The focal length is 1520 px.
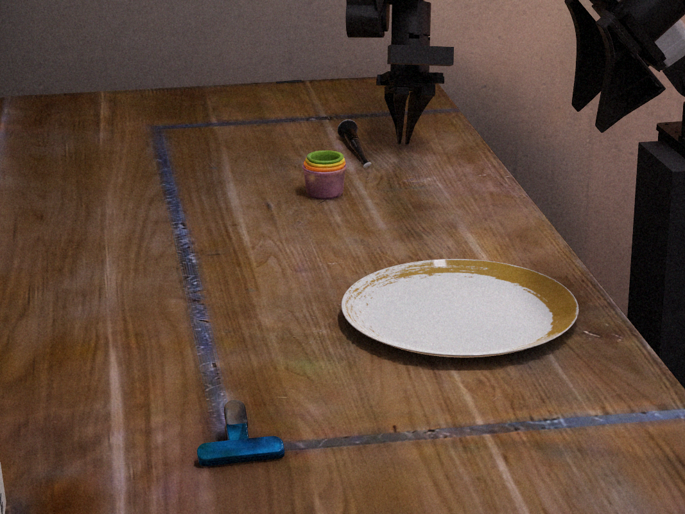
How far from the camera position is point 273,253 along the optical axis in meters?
1.88

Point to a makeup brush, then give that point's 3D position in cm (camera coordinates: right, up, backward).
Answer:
[348,131], at (1.0, 18.8, -227.1)

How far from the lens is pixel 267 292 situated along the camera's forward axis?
5.791 ft

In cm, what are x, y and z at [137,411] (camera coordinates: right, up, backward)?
(-20.1, -15.2, -149.7)

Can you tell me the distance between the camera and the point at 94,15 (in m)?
2.52

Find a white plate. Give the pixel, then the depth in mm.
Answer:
[511, 312], 1697 mm

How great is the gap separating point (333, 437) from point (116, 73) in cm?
127.4

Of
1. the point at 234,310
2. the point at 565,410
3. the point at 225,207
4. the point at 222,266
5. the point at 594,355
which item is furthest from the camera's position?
the point at 225,207

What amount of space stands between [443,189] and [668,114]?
2.620 feet

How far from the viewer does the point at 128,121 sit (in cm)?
239.8

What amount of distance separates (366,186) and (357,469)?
77.5cm

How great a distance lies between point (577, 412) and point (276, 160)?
0.85 m

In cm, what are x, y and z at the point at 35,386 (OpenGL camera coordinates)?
(-31.2, -13.2, -155.0)

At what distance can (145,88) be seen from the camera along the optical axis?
2.57 meters

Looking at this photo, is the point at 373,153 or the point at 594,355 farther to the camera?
the point at 373,153

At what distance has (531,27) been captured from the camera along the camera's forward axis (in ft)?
8.65

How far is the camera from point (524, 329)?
1.66 metres

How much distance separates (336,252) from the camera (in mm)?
1879

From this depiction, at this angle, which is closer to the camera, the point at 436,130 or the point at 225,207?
the point at 225,207
